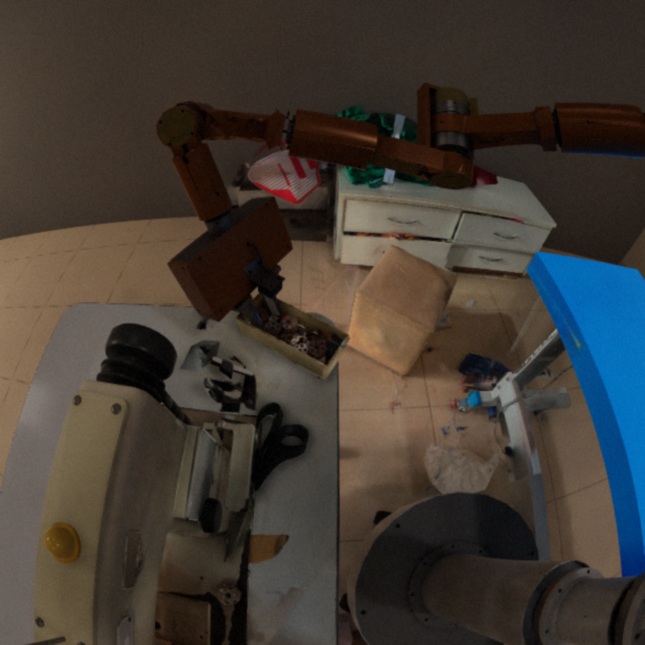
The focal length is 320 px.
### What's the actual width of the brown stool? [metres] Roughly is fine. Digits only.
0.30

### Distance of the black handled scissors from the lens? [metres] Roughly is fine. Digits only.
0.37

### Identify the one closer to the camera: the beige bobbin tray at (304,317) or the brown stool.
beige bobbin tray

